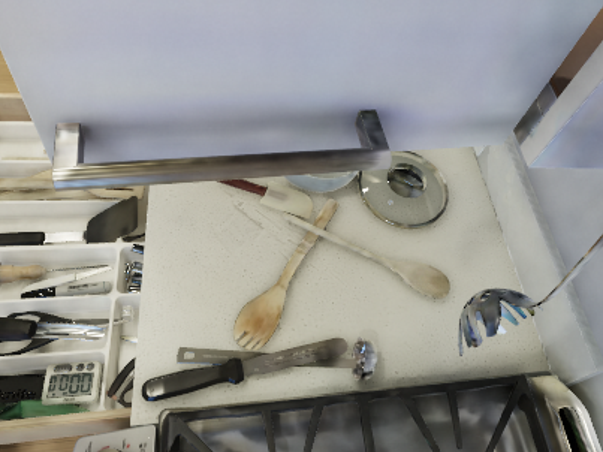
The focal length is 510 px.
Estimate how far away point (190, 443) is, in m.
0.622
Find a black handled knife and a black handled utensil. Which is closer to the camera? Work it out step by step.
Black handled knife: at (186, 377), depth ≈ 68.5 cm
Black handled utensil: at (29, 327), depth ≈ 60.9 cm
Comparison: 60.9 < 68.5
Closer: black handled utensil
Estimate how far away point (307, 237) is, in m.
0.850
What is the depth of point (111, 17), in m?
0.212
